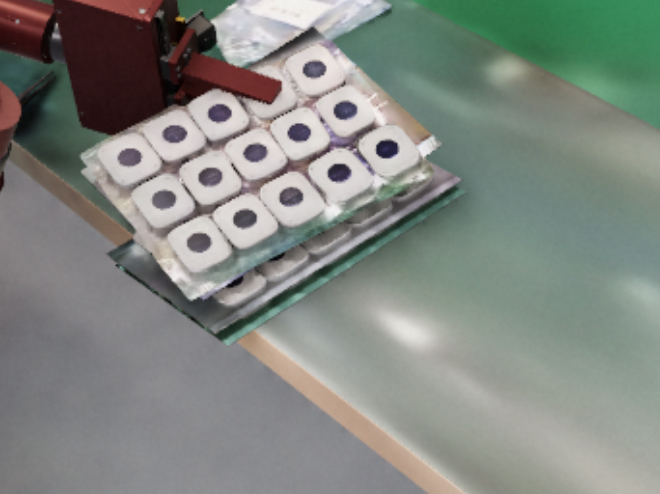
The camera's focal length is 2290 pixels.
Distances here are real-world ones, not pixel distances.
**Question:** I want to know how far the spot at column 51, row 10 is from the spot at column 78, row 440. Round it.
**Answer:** They're about 1.2 m apart.

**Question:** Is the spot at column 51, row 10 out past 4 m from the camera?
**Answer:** Nope.

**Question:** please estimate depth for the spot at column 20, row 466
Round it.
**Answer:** Its depth is about 2.9 m.

